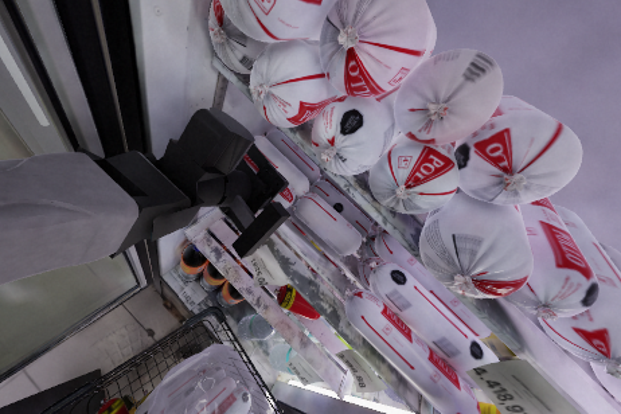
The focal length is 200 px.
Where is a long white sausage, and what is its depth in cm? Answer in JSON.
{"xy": [389, 277], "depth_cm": 35.3}
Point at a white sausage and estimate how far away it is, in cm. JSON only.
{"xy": [483, 235], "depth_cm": 15.0}
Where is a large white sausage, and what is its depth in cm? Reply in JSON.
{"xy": [425, 110], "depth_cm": 15.9}
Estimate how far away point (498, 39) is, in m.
0.42
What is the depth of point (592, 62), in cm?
37.0
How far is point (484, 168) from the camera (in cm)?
15.8
